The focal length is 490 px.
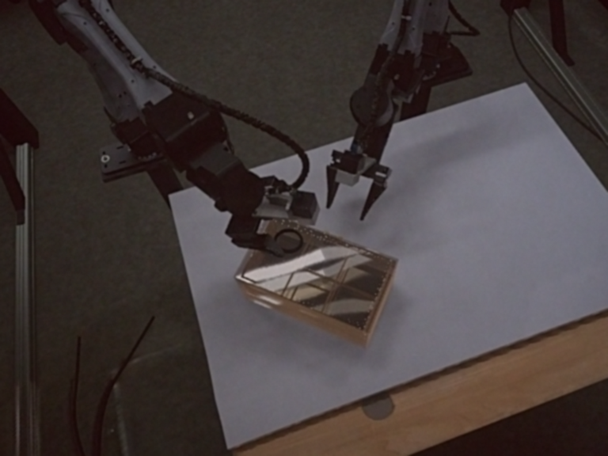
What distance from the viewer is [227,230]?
73.3 centimetres

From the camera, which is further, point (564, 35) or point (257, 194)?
point (564, 35)

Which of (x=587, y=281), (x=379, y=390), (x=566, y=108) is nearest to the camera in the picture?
(x=379, y=390)

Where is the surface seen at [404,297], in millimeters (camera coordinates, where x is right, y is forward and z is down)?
(179, 865, 123)

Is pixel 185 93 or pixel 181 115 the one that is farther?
pixel 181 115

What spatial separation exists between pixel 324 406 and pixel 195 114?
0.50 meters

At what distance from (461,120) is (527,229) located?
27.4 centimetres

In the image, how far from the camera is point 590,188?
3.079 feet

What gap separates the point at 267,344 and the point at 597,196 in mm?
680

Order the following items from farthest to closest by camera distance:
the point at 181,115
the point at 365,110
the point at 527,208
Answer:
the point at 527,208
the point at 365,110
the point at 181,115

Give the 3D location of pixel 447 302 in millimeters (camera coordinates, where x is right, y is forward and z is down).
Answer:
(252, 856, 130)

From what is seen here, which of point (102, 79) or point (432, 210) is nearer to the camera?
point (102, 79)

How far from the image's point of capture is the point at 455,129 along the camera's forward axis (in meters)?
1.02

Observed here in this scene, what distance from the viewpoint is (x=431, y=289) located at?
2.849 ft

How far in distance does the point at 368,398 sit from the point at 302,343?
0.462ft

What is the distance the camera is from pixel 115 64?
0.60 m

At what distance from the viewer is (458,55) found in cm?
108.5

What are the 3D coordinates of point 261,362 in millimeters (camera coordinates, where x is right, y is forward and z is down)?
(-72, 830, 228)

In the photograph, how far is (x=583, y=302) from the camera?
83.9 centimetres

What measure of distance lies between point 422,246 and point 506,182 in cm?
22.2

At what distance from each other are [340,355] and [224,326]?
21.0 cm

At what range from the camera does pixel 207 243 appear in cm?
94.1

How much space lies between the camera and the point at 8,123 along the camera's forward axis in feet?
5.59
